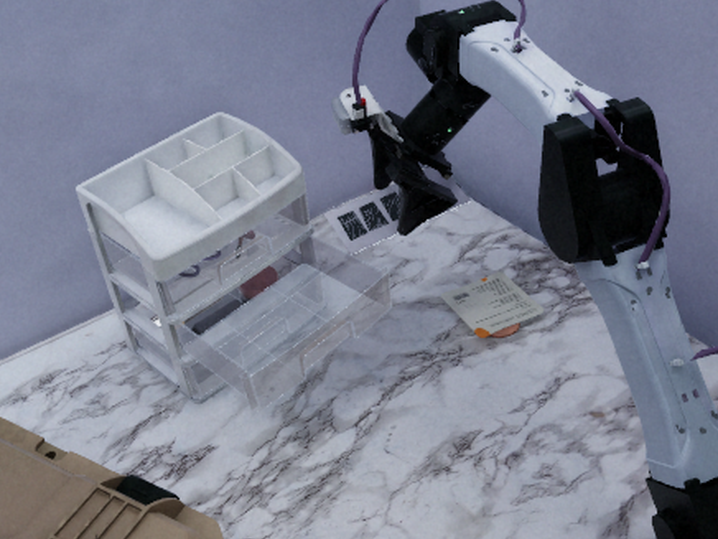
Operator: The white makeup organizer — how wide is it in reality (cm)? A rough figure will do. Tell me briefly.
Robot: Best guess: 32 cm.
